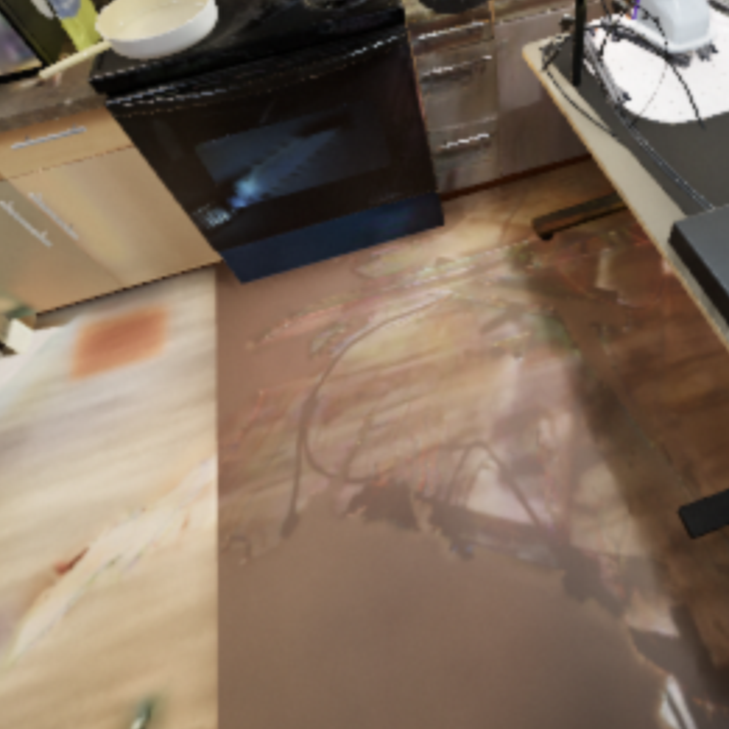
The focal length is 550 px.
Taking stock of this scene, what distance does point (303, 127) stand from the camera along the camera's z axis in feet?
4.771

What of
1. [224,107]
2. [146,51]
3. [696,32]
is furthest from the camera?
[224,107]

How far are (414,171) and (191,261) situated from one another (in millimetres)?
859

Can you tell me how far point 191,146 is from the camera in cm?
146.8

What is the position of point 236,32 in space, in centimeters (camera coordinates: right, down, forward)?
(-32.2, -83.7, 126.5)

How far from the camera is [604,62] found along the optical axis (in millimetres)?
1094

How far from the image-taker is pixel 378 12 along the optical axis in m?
1.183

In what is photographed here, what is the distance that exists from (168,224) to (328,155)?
1.990ft

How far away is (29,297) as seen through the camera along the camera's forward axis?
2.058 metres

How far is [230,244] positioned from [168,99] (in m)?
0.581

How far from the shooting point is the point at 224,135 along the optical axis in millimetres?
1448

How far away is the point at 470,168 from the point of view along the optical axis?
181.6 centimetres

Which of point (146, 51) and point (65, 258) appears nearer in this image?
point (146, 51)

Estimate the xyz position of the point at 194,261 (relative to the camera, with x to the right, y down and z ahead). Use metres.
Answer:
(-0.579, -0.414, 2.028)

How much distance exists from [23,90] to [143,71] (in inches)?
15.11

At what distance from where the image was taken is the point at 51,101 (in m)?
1.386

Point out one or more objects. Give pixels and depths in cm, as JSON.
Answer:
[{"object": "oven door", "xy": [322, 99], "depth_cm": 138.1}]
